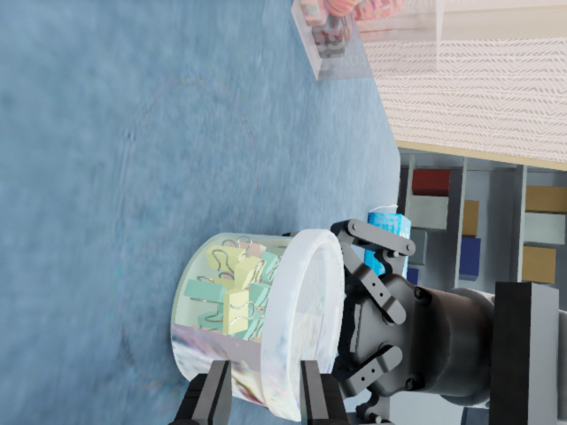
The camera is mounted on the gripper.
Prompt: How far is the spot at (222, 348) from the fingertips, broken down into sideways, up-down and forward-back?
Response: Left: 2.1 centimetres, up: 0.0 centimetres and forward: 3.2 centimetres

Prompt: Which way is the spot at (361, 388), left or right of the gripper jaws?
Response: Right

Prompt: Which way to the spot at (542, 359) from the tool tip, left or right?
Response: Right

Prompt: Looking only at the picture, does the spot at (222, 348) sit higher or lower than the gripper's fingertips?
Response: Higher

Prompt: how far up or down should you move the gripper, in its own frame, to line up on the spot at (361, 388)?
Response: Down: 5.8 centimetres

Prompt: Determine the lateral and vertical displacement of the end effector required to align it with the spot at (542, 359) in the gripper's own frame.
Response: Right: 16.0 centimetres and down: 3.0 centimetres

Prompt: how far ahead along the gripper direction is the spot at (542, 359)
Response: 7.5 centimetres

